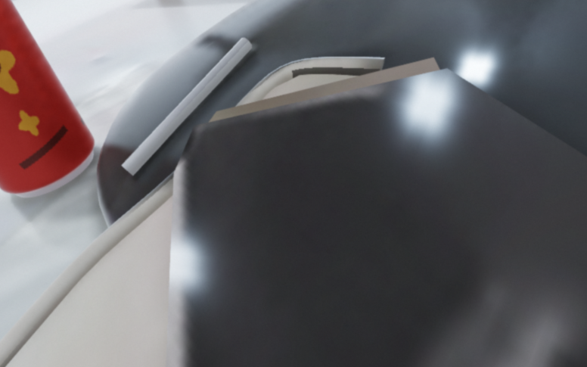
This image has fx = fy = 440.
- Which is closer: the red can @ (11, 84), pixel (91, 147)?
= red can @ (11, 84)
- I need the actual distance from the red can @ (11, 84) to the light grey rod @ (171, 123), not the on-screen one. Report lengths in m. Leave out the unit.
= 0.085
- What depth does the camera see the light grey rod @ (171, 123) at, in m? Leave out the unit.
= 0.182
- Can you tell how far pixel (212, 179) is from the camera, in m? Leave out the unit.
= 0.095
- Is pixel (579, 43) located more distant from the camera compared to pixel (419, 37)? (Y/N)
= N
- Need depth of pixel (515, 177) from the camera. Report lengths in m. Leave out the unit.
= 0.078
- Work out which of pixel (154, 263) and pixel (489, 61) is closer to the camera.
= pixel (154, 263)
